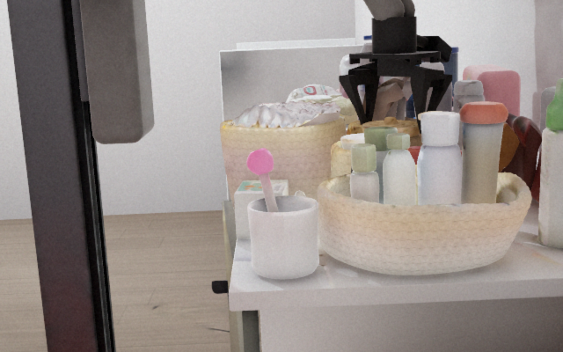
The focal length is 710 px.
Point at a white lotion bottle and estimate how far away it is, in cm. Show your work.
Location: (432, 158)
Endpoints: (418, 158), (461, 158)
Size in pixels = 461 − 418 = 43 px
Physical size ≈ 4.2 cm
Depth = focal length × physical size ÷ size in pixels = 710 × 4.2 ÷ 43 = 69.3 cm
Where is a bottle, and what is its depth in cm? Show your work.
Location: (364, 172)
Endpoints: (351, 173), (377, 173)
Size in pixels = 377 − 351 = 26 px
Physical size ≈ 2.5 cm
Depth = focal length × physical size ÷ size in pixels = 710 × 2.5 ÷ 26 = 68.3 cm
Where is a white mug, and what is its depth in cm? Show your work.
Location: (286, 231)
Endpoints: (250, 238), (317, 232)
Size in pixels = √((317 − 250)² + (238 − 232)²) = 67 px
Physical size ≈ 6.4 cm
Depth = focal length × physical size ÷ size in pixels = 710 × 6.4 ÷ 67 = 67.8 cm
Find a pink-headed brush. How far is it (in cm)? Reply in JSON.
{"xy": [256, 158], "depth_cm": 71.9}
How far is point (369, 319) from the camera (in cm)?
66.9
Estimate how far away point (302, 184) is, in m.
0.905
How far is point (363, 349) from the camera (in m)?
0.676
